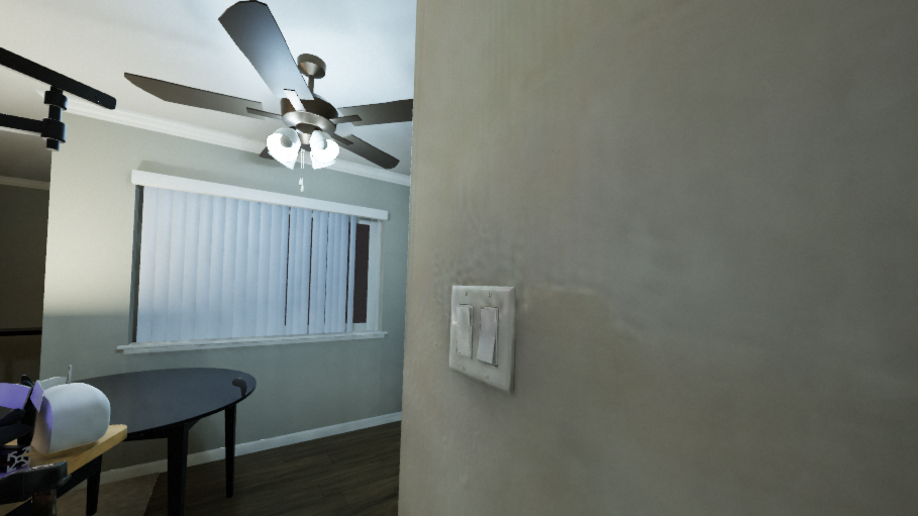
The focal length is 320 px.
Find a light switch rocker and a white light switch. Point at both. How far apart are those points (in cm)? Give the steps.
Light switch rocker: pixel (490, 322), depth ≈ 38.3 cm
White light switch: pixel (497, 375), depth ≈ 37.1 cm
Gap across the image ≈ 5.9 cm
Depth gap = 38.3 - 37.1 = 1.2 cm
Straight-line distance = √(gap across the image² + depth gap²) = √(5.9² + 1.2²) = 6.0 cm
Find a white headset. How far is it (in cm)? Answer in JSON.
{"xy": [69, 408], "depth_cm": 50.0}
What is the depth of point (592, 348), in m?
0.282
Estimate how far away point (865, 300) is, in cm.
16.2
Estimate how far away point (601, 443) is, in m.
0.272
